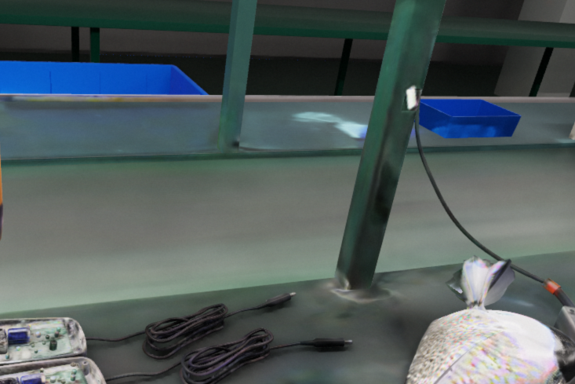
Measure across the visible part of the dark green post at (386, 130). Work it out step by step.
True size: about 5.4 cm
Edges: (368, 126), (410, 137)
Size in pixels = sqrt((410 - 368)^2 + (137 - 126)^2) = 43 px
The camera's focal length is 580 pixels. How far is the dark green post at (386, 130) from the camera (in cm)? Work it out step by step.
Depth = focal length * true size / size in pixels = 580 * 5.4 / 43 = 72.8 cm
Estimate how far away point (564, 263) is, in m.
0.95
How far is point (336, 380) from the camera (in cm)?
64.7
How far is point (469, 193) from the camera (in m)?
1.23
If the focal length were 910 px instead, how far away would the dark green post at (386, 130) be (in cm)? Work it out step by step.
Depth = focal length * true size / size in pixels = 910 * 5.4 / 43 = 114.3 cm
